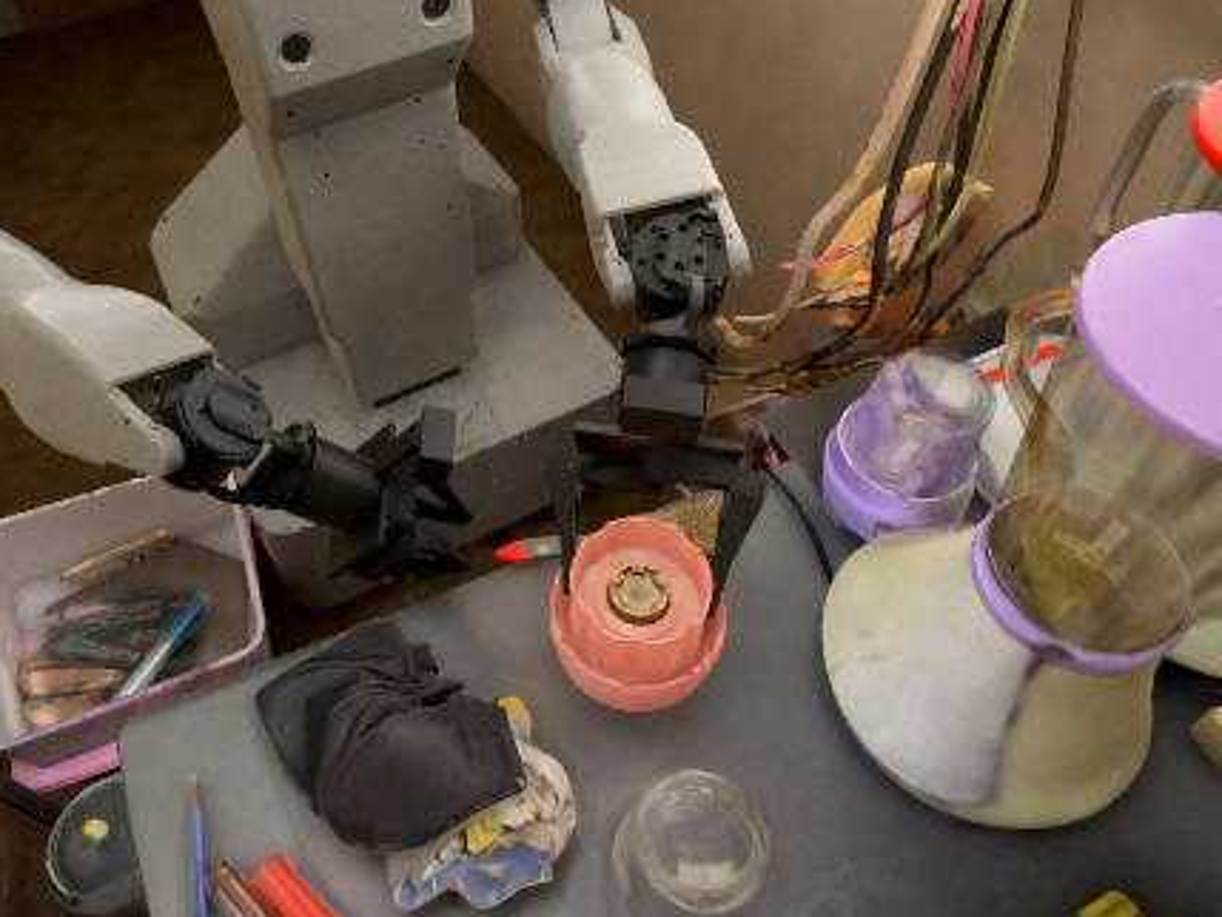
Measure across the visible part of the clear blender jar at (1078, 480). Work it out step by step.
Physical size ≈ 16.6 cm
Edges: (1000, 360), (1179, 634)
Size in the image = √((1179 − 1000)² + (634 − 360)²) = 327 px
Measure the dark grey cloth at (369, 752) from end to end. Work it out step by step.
Physical size ≈ 12.9 cm
Edges: (300, 797), (460, 695)
Size in the image = √((460 − 300)² + (797 − 695)²) = 190 px
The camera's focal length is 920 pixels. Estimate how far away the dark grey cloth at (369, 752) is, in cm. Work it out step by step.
Distance = focal length × physical size / size in the image = 920 × 12.9 / 190 = 62.5 cm
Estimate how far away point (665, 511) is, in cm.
75.2
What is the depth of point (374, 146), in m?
0.873
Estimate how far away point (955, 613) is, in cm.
55.2
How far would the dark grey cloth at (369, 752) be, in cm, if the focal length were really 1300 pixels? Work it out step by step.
Distance = focal length × physical size / size in the image = 1300 × 12.9 / 190 = 88.3 cm
